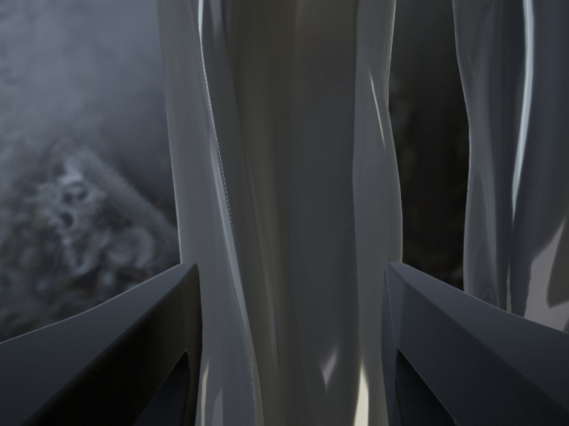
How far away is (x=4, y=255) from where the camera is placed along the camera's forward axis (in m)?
0.182

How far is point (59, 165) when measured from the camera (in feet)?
0.598

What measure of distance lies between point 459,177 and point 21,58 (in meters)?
0.121

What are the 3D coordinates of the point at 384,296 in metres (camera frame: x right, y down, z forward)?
(0.015, 0.013, 0.103)

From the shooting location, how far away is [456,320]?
0.218 feet

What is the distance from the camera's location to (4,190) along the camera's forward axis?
18.2 cm

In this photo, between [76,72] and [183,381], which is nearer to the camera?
[183,381]

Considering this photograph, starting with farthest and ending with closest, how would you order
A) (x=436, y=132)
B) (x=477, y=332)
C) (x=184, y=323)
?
(x=436, y=132) → (x=184, y=323) → (x=477, y=332)

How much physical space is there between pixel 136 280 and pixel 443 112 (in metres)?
0.092

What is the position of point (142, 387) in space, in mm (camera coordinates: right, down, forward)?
(-14, 17, 68)

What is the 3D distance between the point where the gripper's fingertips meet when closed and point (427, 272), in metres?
0.083

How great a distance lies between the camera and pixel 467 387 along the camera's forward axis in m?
0.062

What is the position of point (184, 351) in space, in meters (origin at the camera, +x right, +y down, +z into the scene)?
(-0.013, 0.019, 0.092)

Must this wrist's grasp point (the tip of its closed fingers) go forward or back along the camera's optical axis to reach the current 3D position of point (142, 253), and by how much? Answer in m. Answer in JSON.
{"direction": "forward", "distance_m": 0.075}

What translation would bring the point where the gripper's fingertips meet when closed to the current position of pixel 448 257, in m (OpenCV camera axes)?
(0.042, -0.002, 0.074)

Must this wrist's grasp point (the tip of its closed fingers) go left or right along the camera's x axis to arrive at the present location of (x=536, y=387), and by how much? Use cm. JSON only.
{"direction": "right", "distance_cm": 1.6}

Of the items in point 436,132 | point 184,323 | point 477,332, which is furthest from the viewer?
point 436,132

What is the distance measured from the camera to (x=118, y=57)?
18.3 centimetres

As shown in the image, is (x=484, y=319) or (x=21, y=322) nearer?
(x=484, y=319)

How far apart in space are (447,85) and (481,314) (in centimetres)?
12.3

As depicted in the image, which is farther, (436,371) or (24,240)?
(24,240)

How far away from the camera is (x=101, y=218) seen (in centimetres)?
18.2

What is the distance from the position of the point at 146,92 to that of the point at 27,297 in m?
0.063

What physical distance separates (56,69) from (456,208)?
0.112 meters

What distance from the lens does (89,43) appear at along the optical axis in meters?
0.183

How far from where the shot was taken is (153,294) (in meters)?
0.079
